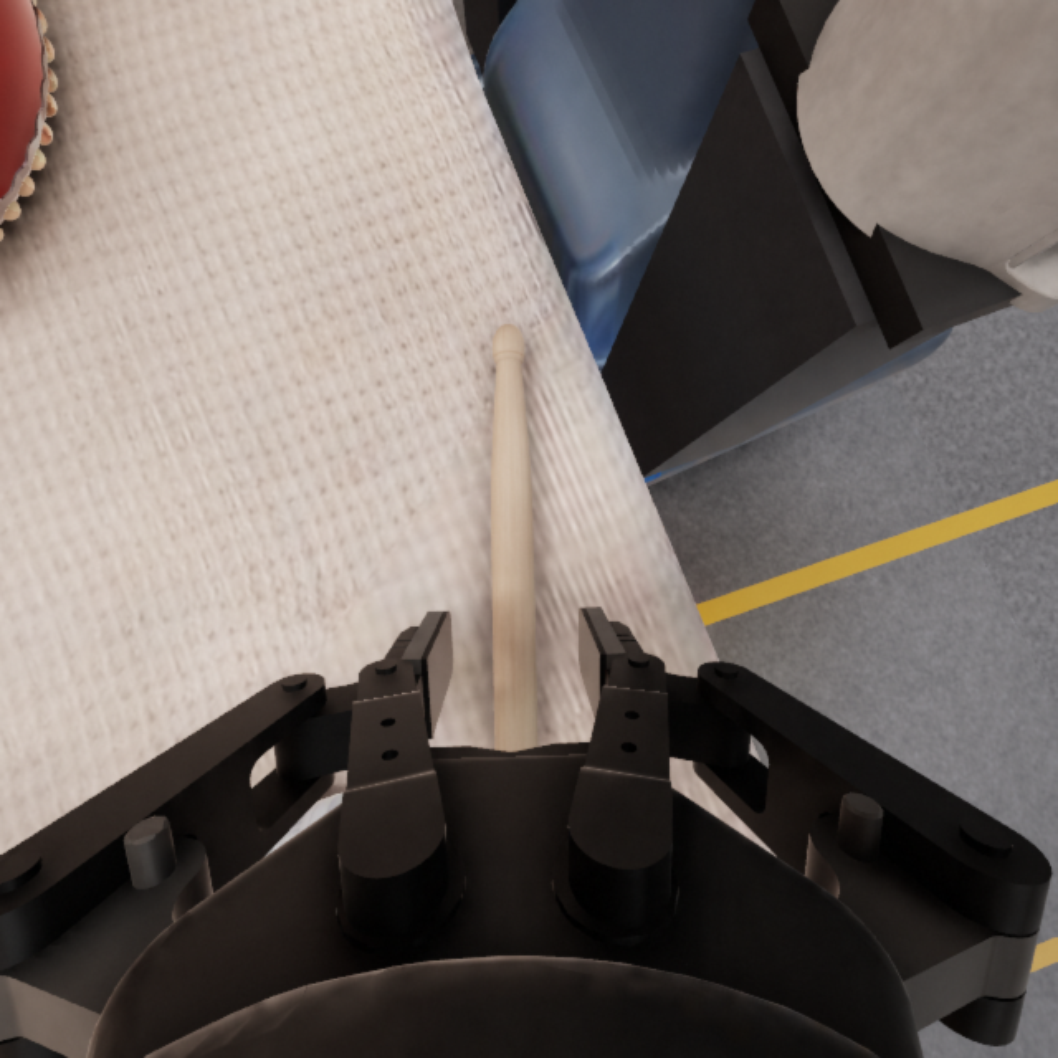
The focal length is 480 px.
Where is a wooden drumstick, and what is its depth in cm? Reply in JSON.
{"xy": [509, 349], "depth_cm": 19.2}
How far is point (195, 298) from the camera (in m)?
0.205
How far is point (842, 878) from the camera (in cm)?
6.5
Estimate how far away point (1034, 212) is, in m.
0.175
